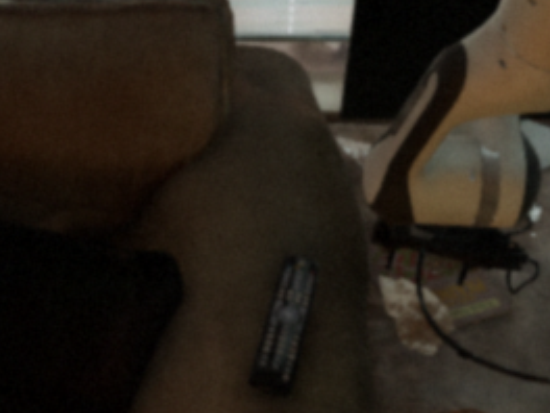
So which is further, pixel x=205, y=224 or the black remote at x=278, y=361? Tell me briefly.
Pixel x=205, y=224 is deeper.
Can you see whether pixel x=519, y=301 or pixel x=540, y=9 is farther from the camera? Tell me briefly.
Pixel x=519, y=301 is more distant.
depth of pixel x=36, y=224 relative to pixel x=96, y=368, how much more
(in m) Tell me briefly.
0.28 m.
